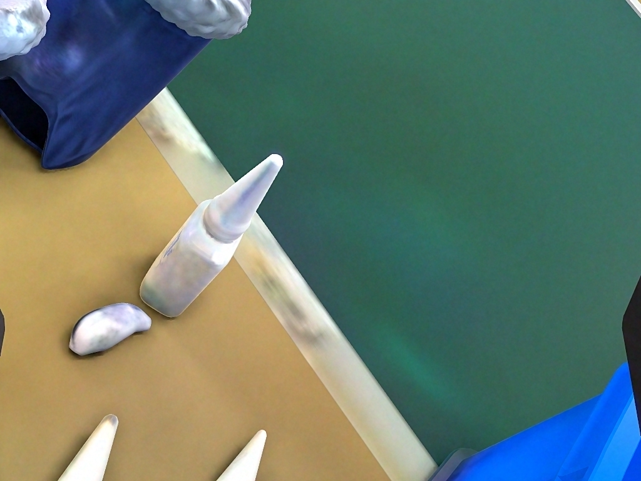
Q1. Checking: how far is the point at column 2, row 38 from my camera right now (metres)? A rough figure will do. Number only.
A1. 0.32

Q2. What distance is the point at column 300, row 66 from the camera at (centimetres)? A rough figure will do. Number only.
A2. 69

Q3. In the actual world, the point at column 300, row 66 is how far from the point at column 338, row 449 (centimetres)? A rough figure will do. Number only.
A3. 36

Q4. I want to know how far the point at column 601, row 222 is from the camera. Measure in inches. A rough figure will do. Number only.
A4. 33

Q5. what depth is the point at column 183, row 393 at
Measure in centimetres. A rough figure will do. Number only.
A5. 45

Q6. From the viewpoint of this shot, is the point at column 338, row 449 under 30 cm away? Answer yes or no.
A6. No.

